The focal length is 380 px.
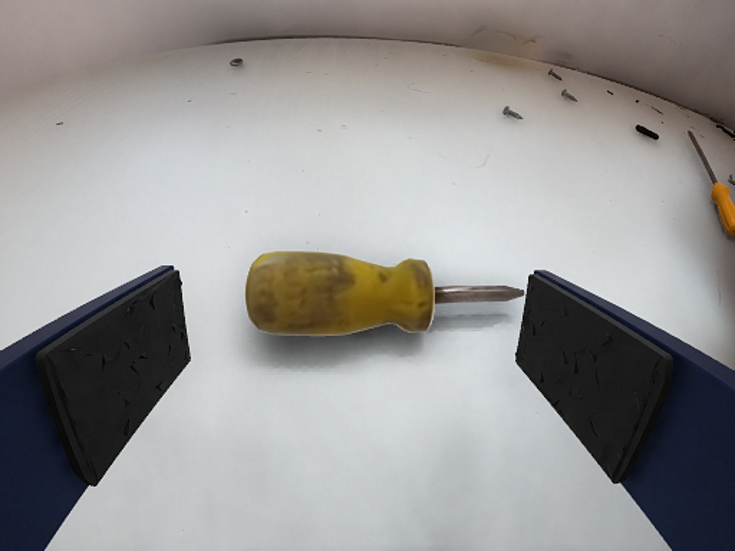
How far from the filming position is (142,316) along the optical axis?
0.220 ft

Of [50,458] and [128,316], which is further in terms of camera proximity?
[128,316]

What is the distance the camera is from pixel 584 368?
0.063 meters

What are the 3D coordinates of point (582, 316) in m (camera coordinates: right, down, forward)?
(0.042, 0.008, 0.065)

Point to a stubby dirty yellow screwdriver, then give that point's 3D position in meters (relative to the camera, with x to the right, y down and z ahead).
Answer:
(297, 294), at (-0.022, 0.006, 0.115)

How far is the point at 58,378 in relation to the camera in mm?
40

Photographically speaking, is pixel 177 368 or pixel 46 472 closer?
pixel 46 472

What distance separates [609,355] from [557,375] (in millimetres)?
19

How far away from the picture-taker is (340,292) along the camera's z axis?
0.118m

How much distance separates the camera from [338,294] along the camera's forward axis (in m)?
0.117

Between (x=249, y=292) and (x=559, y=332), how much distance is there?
0.295ft

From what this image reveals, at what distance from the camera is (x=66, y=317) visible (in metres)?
0.049

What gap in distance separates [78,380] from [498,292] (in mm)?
130

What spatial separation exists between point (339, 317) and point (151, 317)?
0.061 metres

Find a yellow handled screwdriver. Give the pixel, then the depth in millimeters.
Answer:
(729,225), 181 millimeters

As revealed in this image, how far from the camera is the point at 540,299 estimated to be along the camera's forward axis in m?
0.083

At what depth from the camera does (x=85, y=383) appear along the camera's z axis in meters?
0.046

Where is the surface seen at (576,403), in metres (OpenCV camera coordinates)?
(0.042, 0.026, 0.064)

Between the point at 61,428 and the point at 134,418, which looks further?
the point at 134,418
